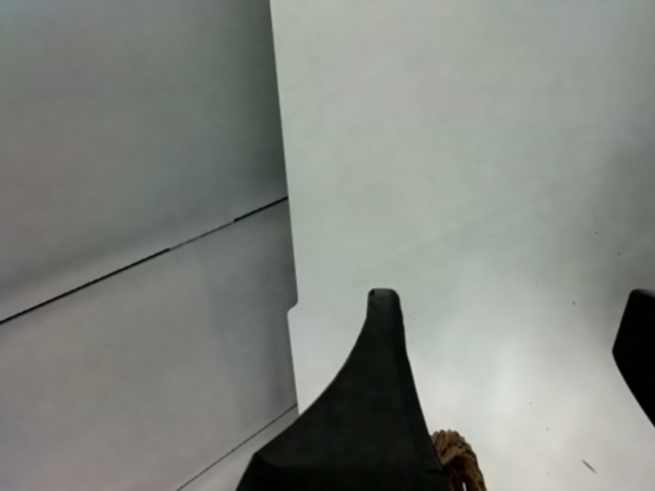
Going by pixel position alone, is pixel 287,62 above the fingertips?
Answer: yep
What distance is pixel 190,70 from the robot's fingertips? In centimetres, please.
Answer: 38.5 cm
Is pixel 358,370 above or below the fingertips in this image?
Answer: below
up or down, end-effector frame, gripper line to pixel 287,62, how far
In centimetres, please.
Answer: up by 3.4 cm
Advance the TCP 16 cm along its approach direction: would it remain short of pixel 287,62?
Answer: yep
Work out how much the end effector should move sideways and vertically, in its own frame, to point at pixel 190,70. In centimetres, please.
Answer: left by 17.6 cm / up by 2.6 cm
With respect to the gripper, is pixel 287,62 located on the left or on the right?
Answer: left
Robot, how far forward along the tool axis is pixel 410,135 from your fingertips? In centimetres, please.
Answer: 21.7 cm
